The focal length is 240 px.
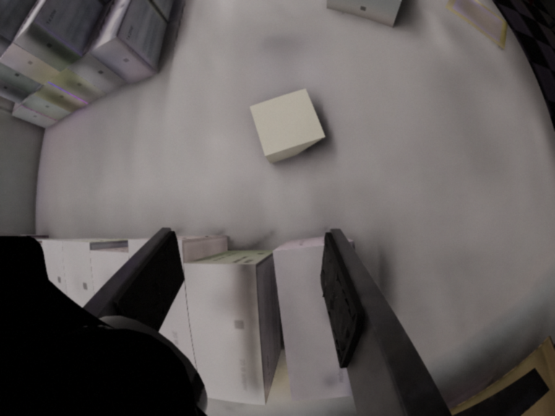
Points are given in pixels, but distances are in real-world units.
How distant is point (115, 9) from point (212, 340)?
346 mm

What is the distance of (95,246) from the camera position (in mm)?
151

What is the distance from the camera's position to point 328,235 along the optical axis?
8.7 centimetres

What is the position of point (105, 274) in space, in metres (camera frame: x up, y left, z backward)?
(-0.048, 0.124, -0.141)

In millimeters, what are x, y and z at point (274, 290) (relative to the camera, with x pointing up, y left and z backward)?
(-65, 3, -183)

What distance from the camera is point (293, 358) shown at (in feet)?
0.395

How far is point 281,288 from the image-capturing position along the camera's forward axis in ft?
0.408

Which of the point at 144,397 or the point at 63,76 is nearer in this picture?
the point at 144,397

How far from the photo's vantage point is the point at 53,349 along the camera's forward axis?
0.011 meters

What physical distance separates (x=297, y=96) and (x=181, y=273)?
6.50 inches

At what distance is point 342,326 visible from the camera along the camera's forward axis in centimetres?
5.8

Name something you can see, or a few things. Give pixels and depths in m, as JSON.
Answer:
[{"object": "white box", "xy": [221, 299], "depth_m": 0.128}, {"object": "flat translucent rectangle", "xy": [477, 21], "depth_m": 0.189}, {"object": "stack box", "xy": [69, 32], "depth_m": 0.140}]

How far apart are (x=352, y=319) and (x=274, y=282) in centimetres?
14.3

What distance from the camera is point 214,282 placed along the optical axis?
13.0cm

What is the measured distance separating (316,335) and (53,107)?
0.436 m

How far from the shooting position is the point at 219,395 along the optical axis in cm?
12.4

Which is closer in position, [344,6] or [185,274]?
[185,274]
